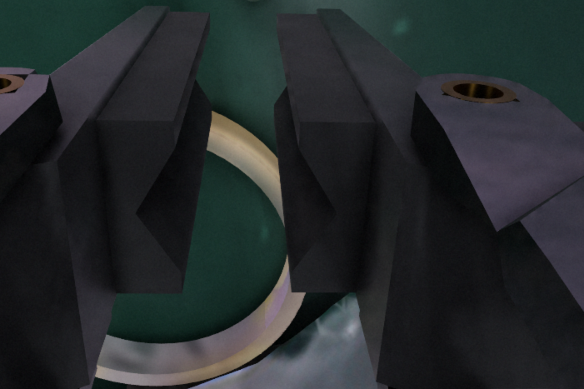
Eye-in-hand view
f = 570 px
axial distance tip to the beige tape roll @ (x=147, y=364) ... 2.5 centimetres
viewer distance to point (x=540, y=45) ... 14.1 centimetres
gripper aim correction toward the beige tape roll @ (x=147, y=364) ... 3.1 centimetres left / 9.8 centimetres down
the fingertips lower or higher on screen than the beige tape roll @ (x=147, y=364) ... higher
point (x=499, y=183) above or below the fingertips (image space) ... below
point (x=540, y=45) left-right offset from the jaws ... 7.3 centimetres right
